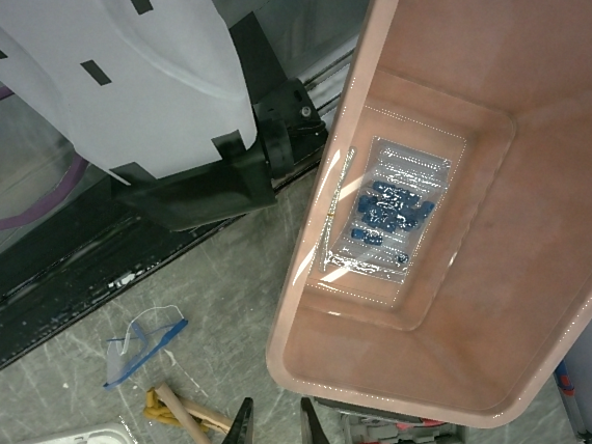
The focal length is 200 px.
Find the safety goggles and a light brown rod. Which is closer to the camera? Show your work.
Safety goggles: at (169, 321), depth ≈ 27.5 cm
Light brown rod: at (189, 422), depth ≈ 31.5 cm
Depths: 27.5 < 31.5
Closer to the camera: safety goggles
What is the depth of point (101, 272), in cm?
27.8
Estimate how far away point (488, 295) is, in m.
0.197
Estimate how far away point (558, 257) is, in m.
0.159
